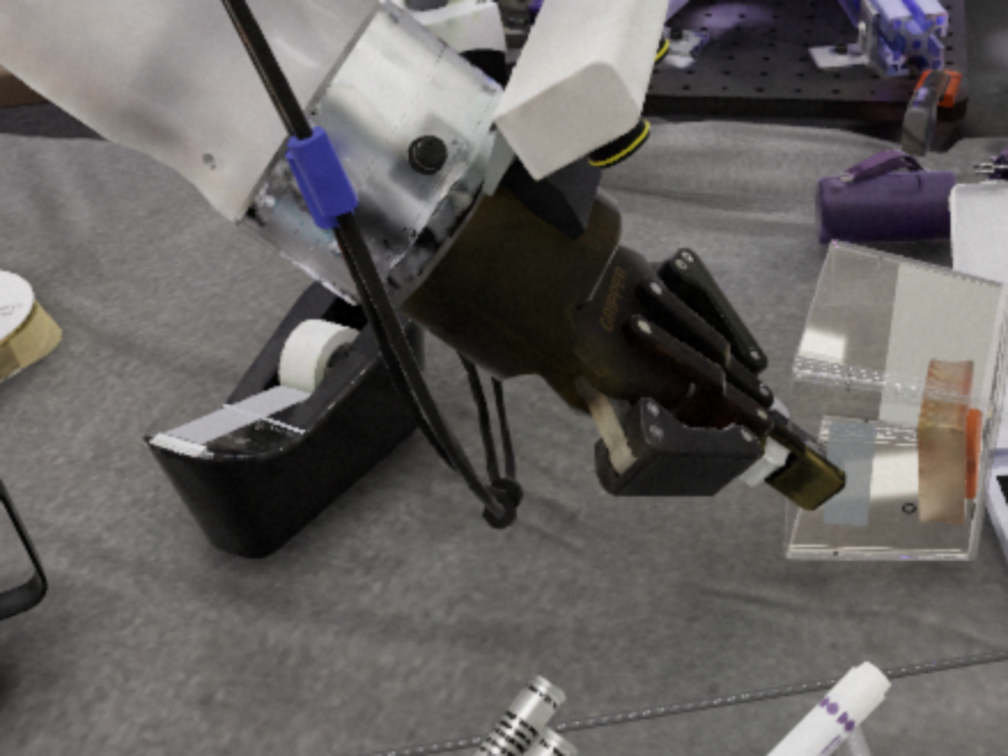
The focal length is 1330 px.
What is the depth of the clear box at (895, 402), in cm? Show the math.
Actual span ≈ 12.2 cm
Endpoints: (876, 560), (913, 259)
Apparent span = √((913 - 876)² + (560 - 259)²) = 303 px
Distance = focal length · actual span / apparent span = 1330 · 12.2 / 303 = 53.6 cm
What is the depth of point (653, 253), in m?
0.774
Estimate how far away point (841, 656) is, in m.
0.538
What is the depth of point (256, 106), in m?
0.389
